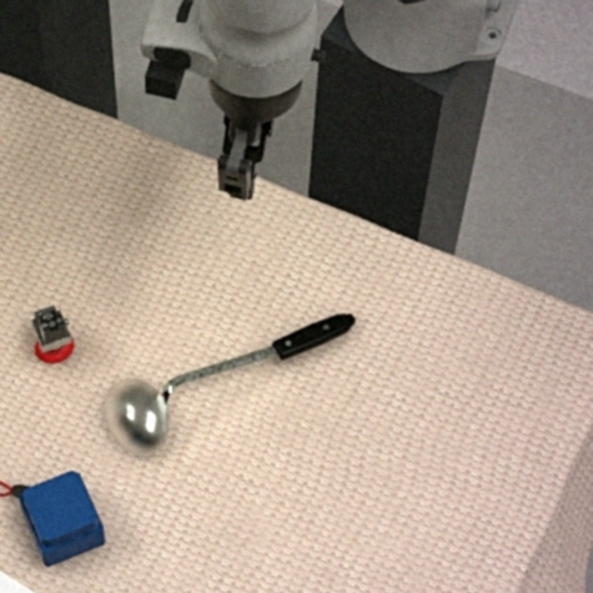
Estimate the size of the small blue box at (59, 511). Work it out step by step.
Actual span ≈ 7.4 cm
Opposite edges: (47, 480), (77, 555)
Span in pixels = sqrt((77 - 47)^2 + (555 - 480)^2) = 81 px
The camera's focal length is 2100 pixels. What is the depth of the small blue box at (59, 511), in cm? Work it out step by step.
Depth = focal length * actual span / span in pixels = 2100 * 7.4 / 81 = 191.9 cm
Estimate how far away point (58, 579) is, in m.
1.870
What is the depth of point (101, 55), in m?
2.654
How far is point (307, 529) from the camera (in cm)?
188.1
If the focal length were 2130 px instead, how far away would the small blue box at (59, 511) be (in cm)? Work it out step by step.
Depth = focal length * actual span / span in pixels = 2130 * 7.4 / 81 = 194.6 cm
